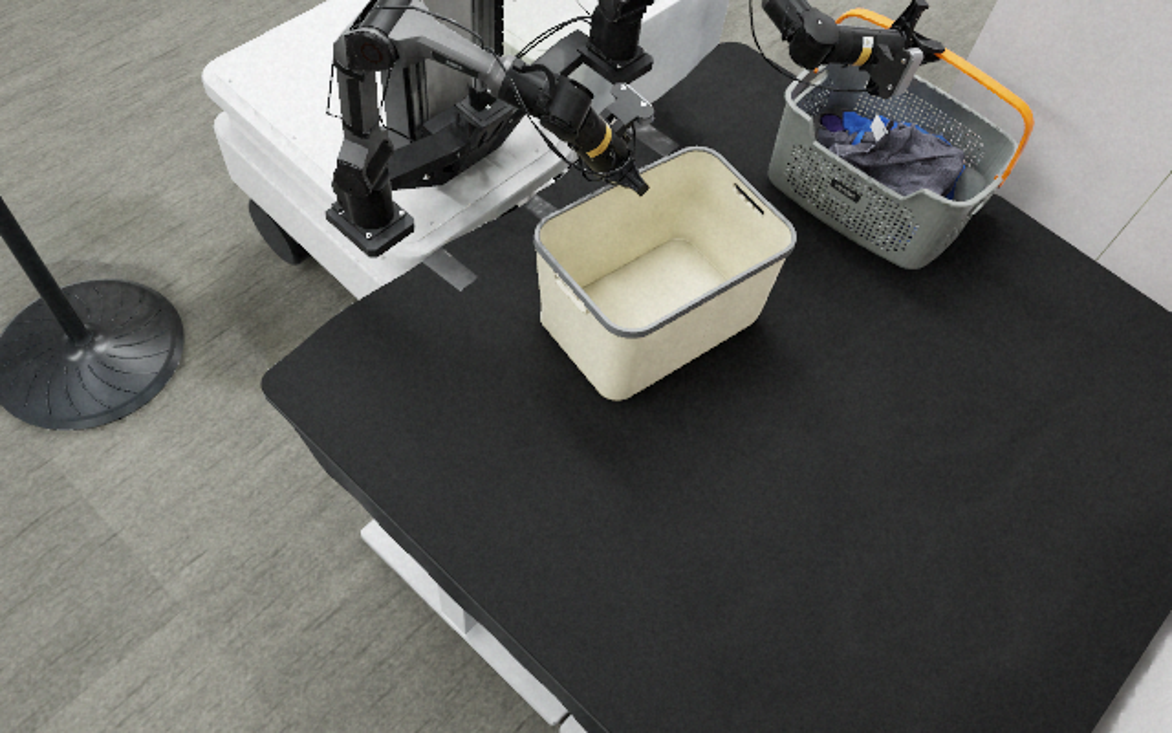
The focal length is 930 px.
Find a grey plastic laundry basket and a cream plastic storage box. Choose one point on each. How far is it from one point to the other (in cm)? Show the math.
Grey plastic laundry basket: pixel (925, 246), depth ≈ 156.2 cm
Cream plastic storage box: pixel (599, 255), depth ≈ 150.4 cm
Gap across the image ≈ 54.8 cm
Depth gap = 156.2 - 150.4 = 5.8 cm
Straight-line distance = √(gap across the image² + depth gap²) = √(54.8² + 5.8²) = 55.1 cm
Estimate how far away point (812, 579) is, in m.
1.306
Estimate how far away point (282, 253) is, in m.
2.389
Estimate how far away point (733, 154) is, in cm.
175.4
